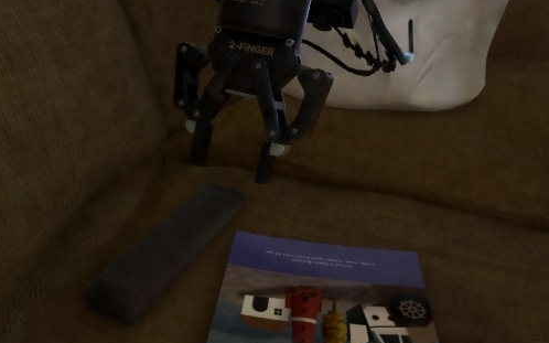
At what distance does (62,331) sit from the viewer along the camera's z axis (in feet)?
1.134

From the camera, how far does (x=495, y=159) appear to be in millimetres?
605

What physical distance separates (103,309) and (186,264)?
78mm

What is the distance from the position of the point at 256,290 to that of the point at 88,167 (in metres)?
0.154

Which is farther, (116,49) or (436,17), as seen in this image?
(436,17)

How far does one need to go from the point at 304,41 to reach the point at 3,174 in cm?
32.0

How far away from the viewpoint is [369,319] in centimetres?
36.8

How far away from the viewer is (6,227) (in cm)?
28.2

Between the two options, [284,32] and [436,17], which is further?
[436,17]

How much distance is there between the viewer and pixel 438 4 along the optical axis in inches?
25.35

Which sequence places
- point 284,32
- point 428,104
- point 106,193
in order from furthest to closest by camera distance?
point 428,104
point 106,193
point 284,32

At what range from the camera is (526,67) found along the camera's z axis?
35.36 inches

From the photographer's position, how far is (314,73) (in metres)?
0.409

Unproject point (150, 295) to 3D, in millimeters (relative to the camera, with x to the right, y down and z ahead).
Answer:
(-93, 92, 377)

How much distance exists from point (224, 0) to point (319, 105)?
0.379ft

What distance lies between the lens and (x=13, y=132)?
0.290m

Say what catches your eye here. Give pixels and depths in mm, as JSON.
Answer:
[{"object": "dark grey remote control", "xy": [174, 236], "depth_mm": 426}]

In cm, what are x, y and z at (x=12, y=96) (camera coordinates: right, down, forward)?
(-15.5, -4.4, 29.2)
